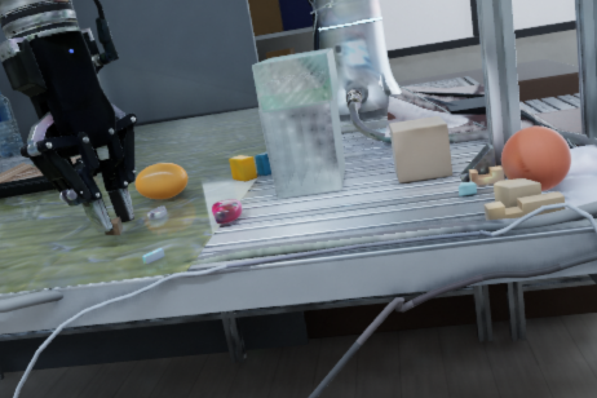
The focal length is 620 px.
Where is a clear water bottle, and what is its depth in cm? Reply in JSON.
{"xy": [7, 149], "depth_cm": 154.1}
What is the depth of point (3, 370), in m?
2.074
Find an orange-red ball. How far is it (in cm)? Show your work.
Pixel: (526, 153)
Endpoints: (505, 145), (569, 167)
Apparent size = sqrt((569 - 505)^2 + (167 - 145)^2) = 68 px
Physical size: about 6.0 cm
Distance = focal length * physical size / apparent size = 620 * 6.0 / 68 = 54.7 cm
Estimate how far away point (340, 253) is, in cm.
51.8
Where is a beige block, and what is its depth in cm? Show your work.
Pixel: (427, 142)
Endpoints: (392, 153), (449, 145)
Apparent size = sqrt((449 - 392)^2 + (153 - 145)^2) = 58 px
Physical size: about 6.3 cm
Distance = focal length * physical size / apparent size = 620 * 6.3 / 58 = 67.3 cm
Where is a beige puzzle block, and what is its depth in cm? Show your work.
Pixel: (523, 188)
Endpoints: (495, 195), (541, 190)
Apparent size = sqrt((541 - 495)^2 + (195 - 190)^2) = 46 px
Physical size: about 3.8 cm
Distance = focal length * physical size / apparent size = 620 * 3.8 / 46 = 51.2 cm
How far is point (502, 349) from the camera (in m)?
1.718
